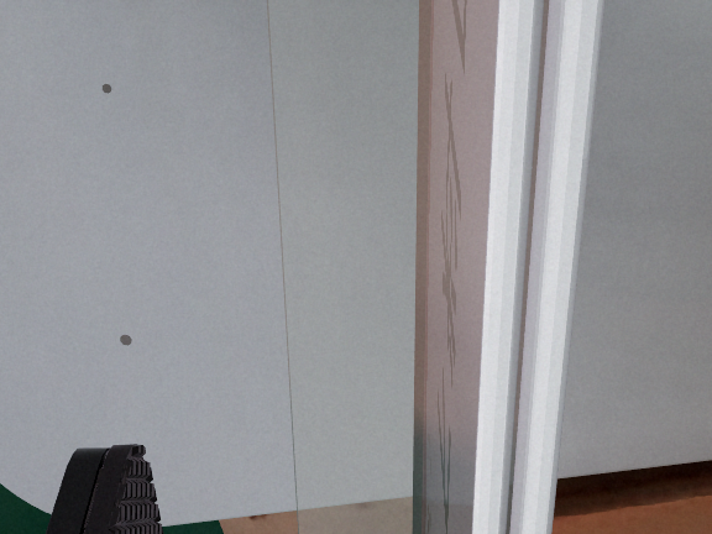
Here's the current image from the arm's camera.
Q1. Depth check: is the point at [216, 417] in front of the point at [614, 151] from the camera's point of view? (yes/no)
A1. no

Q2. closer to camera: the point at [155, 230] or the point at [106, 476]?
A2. the point at [106, 476]

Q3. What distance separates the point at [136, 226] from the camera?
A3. 37.9 centimeters

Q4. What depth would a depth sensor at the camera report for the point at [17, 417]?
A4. 42.0 centimeters

